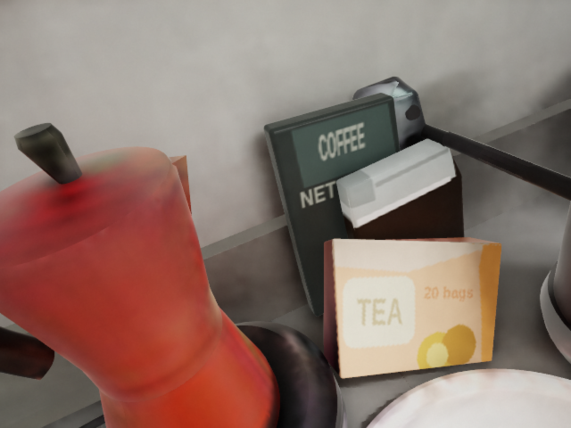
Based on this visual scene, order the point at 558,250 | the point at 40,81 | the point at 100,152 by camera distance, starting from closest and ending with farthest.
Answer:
the point at 100,152 < the point at 40,81 < the point at 558,250

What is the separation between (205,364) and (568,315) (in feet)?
0.843

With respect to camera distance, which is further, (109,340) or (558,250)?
(558,250)

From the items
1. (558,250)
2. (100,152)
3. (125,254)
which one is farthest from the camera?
(558,250)

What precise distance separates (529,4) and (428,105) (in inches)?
4.87

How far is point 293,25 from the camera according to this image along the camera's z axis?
281mm

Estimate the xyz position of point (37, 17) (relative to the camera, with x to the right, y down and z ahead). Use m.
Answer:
(-0.143, -0.113, 0.225)

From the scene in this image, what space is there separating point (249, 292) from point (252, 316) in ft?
0.095

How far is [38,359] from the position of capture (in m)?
0.190

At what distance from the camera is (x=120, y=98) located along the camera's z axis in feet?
0.854

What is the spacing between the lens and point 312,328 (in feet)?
1.209

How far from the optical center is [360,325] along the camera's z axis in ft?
0.926

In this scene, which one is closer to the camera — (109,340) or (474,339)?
(109,340)

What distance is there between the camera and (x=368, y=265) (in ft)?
0.934

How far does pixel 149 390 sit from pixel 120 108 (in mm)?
178

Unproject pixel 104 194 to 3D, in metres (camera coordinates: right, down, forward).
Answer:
(-0.072, -0.008, 0.155)

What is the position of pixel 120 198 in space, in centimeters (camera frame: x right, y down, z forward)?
(-6.4, -0.6, 15.3)

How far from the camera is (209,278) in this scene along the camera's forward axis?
1.094 ft

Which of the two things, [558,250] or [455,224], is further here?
[558,250]

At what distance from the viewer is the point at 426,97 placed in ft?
1.160

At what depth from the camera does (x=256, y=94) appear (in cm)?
29.3

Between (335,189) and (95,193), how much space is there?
0.639ft

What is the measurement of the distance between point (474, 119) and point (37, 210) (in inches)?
14.96
